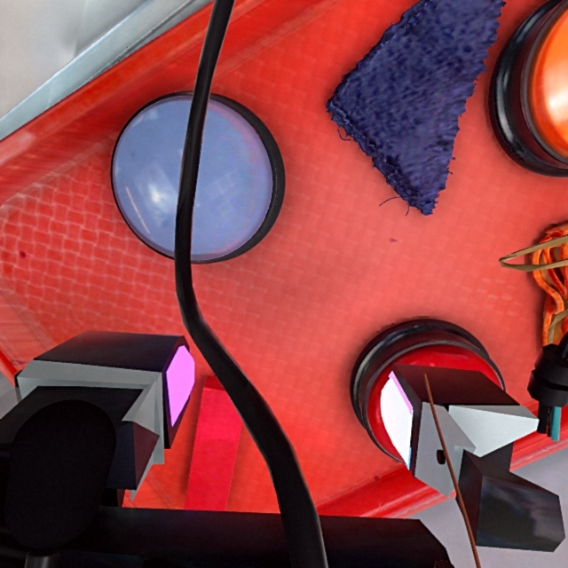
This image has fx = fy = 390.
1. What's the range from the camera to the dark blue folded cloth located at (421, 65)?
A: 0.32 m
B: 0.10 m
C: 0.05 m
D: 0.18 m
D
2. How far back from the surface at (140, 373) is the surface at (526, 103) along the optical axis?
A: 0.08 m
B: 0.06 m
A
3. Along the viewing direction, how far away is the surface at (478, 307)?
A: 0.12 m
B: 0.41 m
C: 0.78 m
D: 0.22 m
D
4. Estimate, in the real 3D scene, the distance from the dark blue folded cloth located at (421, 65) to the surface at (140, 373).
A: 0.38 m
B: 0.82 m
C: 0.18 m
C
